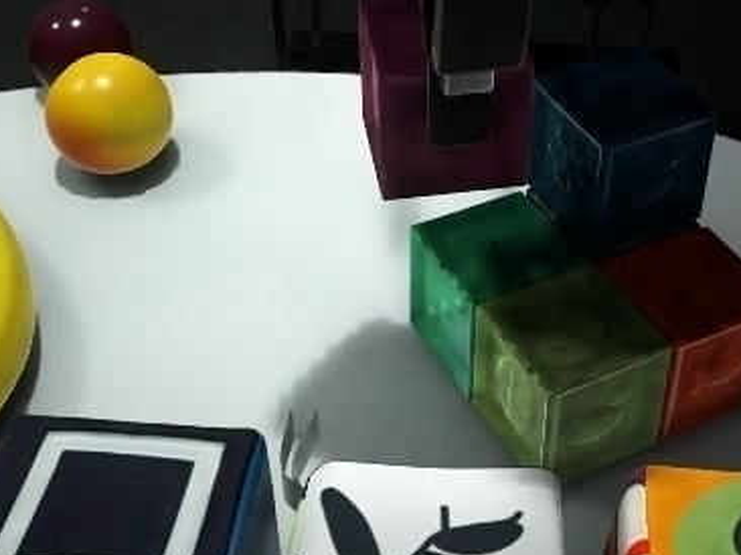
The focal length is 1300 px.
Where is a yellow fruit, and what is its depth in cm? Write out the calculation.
Position in the image: (94, 92)
Opposite edges: (65, 69), (153, 157)
Apparent span = √((153 - 65)² + (157 - 69)²) = 124 px
Real span ≈ 5.9 cm
Depth = focal length · real span / apparent span = 1300 · 5.9 / 124 = 61.9 cm
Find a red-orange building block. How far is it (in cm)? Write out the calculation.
Position in the image: (697, 314)
Opposite edges: (675, 237), (735, 410)
Apparent span = √((735 - 675)² + (410 - 237)²) = 183 px
Real span ≈ 7.4 cm
Depth = focal length · real span / apparent span = 1300 · 7.4 / 183 = 52.6 cm
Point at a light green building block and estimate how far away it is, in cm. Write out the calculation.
Position in the image: (533, 385)
Opposite edges: (533, 283), (610, 461)
Apparent span = √((610 - 533)² + (461 - 283)²) = 194 px
Real span ≈ 7.5 cm
Depth = focal length · real span / apparent span = 1300 · 7.5 / 194 = 50.3 cm
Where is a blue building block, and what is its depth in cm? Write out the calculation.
Position in the image: (628, 142)
Opposite edges: (599, 58), (647, 234)
Apparent span = √((647 - 599)² + (234 - 58)²) = 182 px
Real span ≈ 7.5 cm
Depth = focal length · real span / apparent span = 1300 · 7.5 / 182 = 53.6 cm
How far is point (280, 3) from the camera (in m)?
0.84
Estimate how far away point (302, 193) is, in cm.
63.2
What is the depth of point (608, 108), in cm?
50.7
